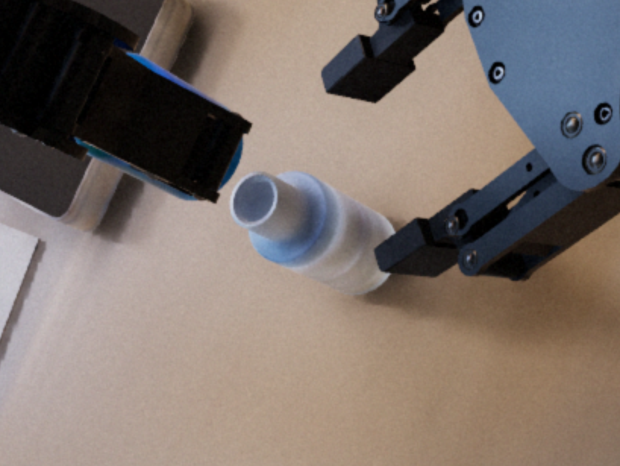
Looking at the small bottle seen at (285,226) and the surface at (25,147), the one further back is the surface at (25,147).
Looking at the surface at (67,147) and the surface at (607,117), the one further back is the surface at (607,117).
The surface at (428,251) lies at roughly 32.5 cm from the camera.
Relative to the camera, the surface at (535,236) sits at a depth of 30.0 cm.
The real-world distance between the surface at (67,147) and the small bottle seen at (285,226) is approximately 12.6 cm.
By my estimate, the surface at (519,270) is 31.6 cm from the camera.
In camera coordinates, the surface at (575,236) has a depth of 30.6 cm.
